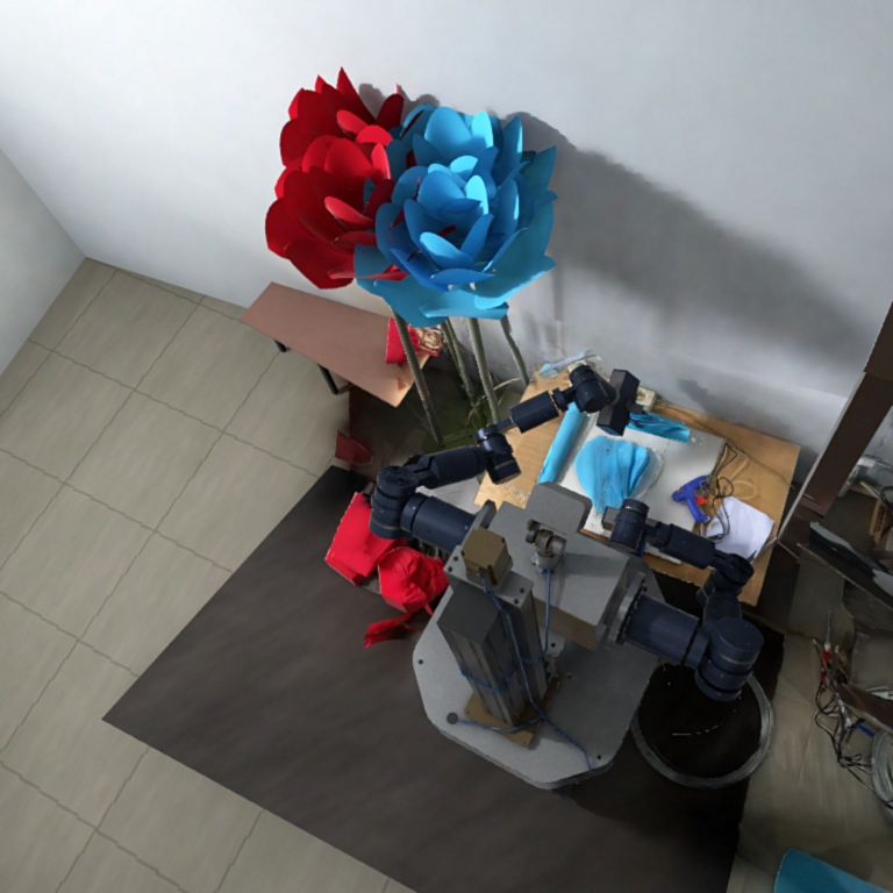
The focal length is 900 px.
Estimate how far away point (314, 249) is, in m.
1.928
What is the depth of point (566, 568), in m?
1.843
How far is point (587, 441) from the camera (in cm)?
256.1
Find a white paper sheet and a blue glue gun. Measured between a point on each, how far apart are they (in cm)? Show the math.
White paper sheet: at (745, 527), depth ~ 239.5 cm
Blue glue gun: at (691, 495), depth ~ 242.9 cm
Gap across the image ~ 15.9 cm
Depth gap = 242.9 - 239.5 = 3.4 cm
Total distance = sqrt(gap across the image**2 + depth gap**2) = sqrt(15.9**2 + 3.4**2) = 16.3 cm
